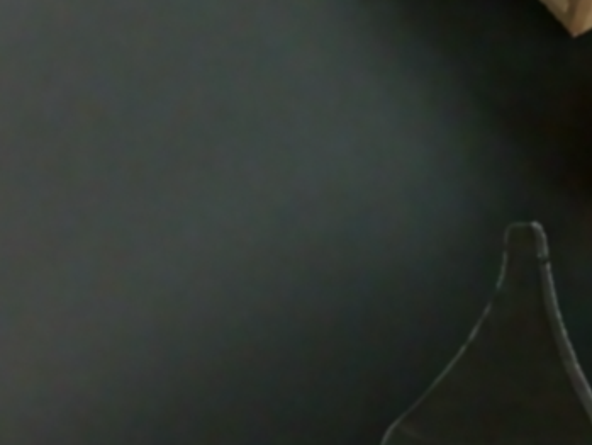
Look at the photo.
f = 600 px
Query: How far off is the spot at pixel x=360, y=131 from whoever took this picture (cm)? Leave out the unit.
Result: 18.5
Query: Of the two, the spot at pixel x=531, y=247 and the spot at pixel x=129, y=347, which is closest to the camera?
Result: spot at pixel x=531, y=247
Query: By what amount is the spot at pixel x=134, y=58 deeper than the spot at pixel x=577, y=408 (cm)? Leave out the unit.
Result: 16.3
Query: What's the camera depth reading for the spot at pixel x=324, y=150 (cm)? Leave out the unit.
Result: 18.6
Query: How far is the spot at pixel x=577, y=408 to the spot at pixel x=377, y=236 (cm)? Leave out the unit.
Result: 12.1
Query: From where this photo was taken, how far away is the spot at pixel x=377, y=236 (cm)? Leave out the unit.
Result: 17.2
